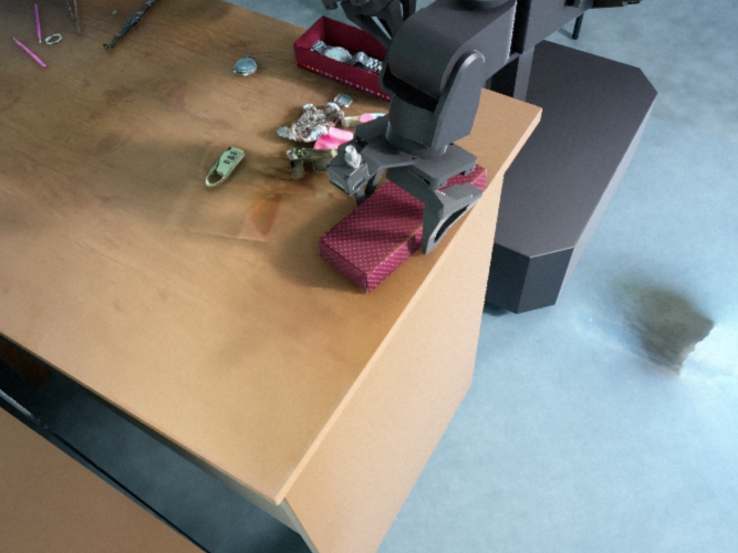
Can you tell me whether the green combination padlock located at (226, 157) or the point at (711, 388) is closer to the camera?
Answer:
The green combination padlock located at (226, 157)
Depth comparison between the point at (382, 442) and the point at (125, 460): which is farther?
Answer:
The point at (125, 460)
Along the viewing direction, how far away is the point at (460, 136)?
Answer:
581 mm
please estimate depth for the point at (466, 241)
Answer:
810 mm
The point at (436, 49) or the point at (397, 227), which one's closer?
Answer:
The point at (436, 49)
Give me the direct distance from the green combination padlock located at (226, 157) to the point at (460, 136).
Answer:
286 mm
